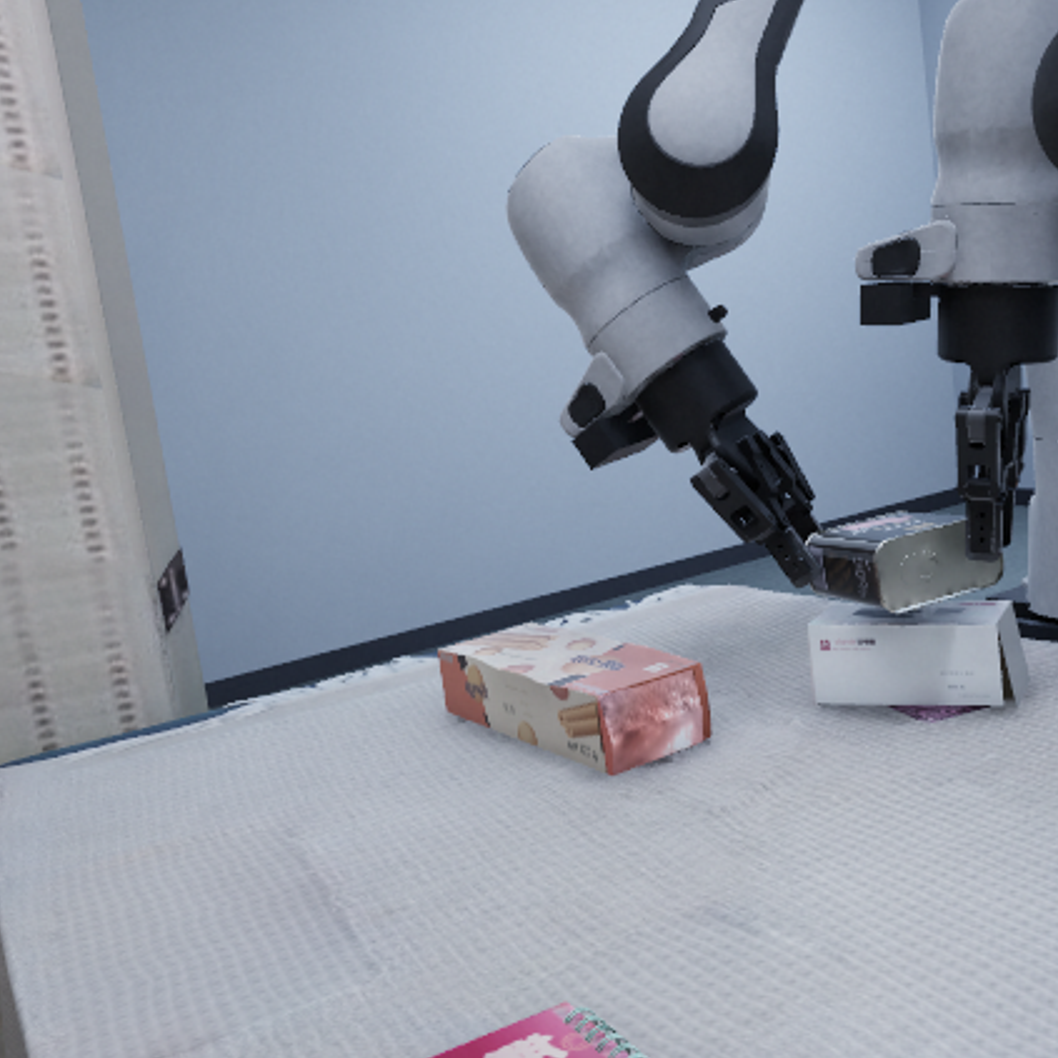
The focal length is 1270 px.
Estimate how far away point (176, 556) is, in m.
1.12
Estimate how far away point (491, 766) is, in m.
0.85
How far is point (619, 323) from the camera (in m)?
0.85
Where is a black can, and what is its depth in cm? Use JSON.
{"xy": [881, 561], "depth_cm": 79.3}
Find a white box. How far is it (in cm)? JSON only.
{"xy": [959, 666], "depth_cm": 82.5}
